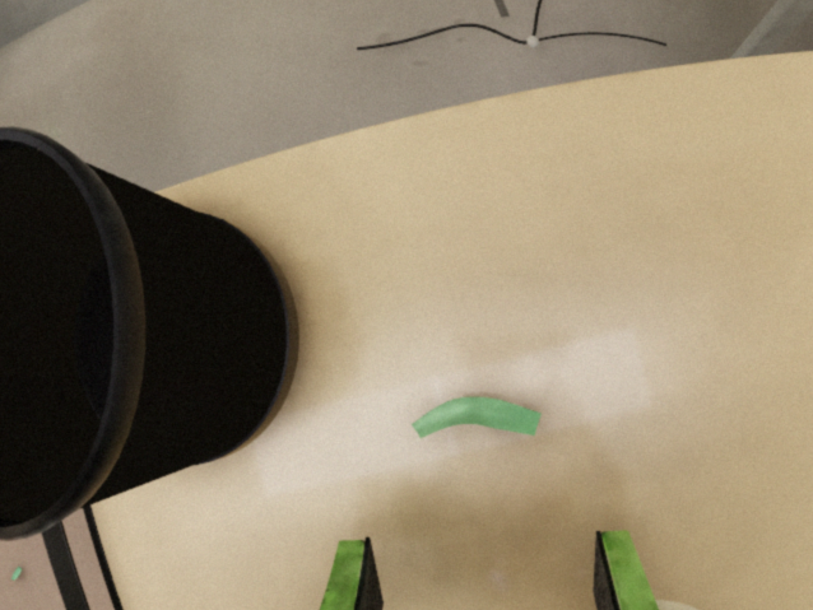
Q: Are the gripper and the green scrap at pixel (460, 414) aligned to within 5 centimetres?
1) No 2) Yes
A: 2) Yes
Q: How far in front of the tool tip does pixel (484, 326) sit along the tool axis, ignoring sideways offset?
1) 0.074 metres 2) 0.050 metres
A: 2) 0.050 metres
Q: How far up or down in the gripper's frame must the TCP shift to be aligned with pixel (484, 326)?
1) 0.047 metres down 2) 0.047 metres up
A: 2) 0.047 metres up
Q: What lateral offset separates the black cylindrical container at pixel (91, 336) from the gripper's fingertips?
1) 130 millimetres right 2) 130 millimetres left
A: 2) 130 millimetres left
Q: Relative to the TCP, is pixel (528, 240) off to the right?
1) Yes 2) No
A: 1) Yes
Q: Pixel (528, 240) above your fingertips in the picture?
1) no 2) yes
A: 2) yes
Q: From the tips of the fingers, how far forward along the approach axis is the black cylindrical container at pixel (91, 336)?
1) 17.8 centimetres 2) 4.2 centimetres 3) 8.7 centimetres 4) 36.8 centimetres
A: 2) 4.2 centimetres
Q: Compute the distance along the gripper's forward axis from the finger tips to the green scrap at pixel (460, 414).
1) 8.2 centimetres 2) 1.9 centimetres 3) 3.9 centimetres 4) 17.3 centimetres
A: 3) 3.9 centimetres
